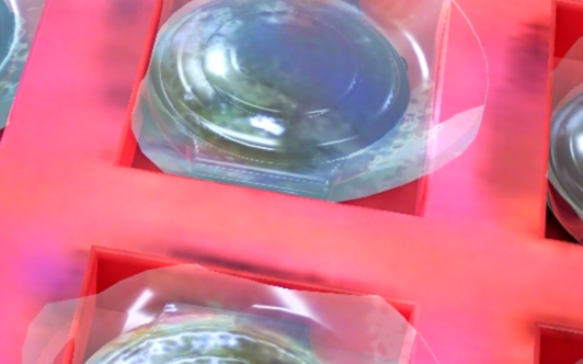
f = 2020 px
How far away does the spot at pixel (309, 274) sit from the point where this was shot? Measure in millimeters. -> 324 millimeters
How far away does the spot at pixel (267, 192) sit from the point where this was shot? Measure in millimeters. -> 336 millimeters
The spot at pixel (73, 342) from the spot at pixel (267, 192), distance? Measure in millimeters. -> 45 millimeters
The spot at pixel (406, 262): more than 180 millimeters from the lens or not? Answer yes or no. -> Yes
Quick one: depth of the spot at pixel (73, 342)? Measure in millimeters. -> 310 millimeters
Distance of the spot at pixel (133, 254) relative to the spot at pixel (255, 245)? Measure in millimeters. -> 20 millimeters
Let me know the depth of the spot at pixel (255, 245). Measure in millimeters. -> 327 millimeters
